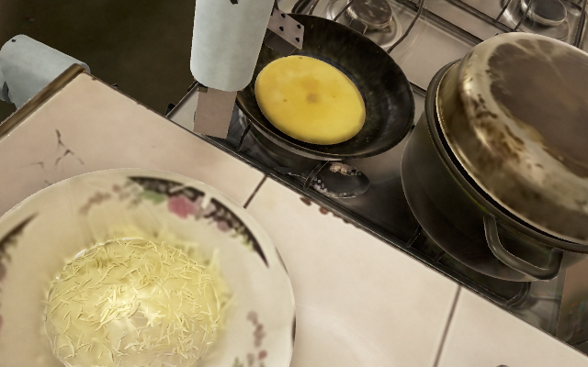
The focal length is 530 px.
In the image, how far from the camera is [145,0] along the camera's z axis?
6.240ft

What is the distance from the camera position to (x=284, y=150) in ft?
2.13

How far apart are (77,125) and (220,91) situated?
0.14 m

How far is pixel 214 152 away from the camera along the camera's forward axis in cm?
49.4

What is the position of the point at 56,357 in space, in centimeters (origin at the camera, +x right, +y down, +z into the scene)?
(-16.1, 11.8, 36.2)

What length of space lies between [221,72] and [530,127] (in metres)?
0.28

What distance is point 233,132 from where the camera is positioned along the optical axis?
0.65m

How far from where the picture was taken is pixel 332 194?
626mm

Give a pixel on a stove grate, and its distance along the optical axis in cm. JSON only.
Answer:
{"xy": [377, 230], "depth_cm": 60.3}

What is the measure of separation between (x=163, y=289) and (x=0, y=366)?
0.11m

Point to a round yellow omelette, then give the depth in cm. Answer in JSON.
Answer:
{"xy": [320, 100], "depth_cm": 63.5}

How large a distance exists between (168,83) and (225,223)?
4.548 feet

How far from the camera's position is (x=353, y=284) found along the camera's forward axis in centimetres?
45.4

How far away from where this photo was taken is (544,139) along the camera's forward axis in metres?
0.47

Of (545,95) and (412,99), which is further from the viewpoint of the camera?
(412,99)

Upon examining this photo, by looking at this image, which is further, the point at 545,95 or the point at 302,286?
the point at 545,95

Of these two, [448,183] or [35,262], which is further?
[448,183]

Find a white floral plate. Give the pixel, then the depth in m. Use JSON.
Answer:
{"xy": [29, 266], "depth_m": 0.375}

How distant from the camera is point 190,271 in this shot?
15.95 inches

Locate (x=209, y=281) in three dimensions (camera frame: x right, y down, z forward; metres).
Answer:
(-0.066, 0.075, 0.412)

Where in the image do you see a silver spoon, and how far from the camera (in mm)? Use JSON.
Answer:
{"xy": [330, 174], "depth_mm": 643}
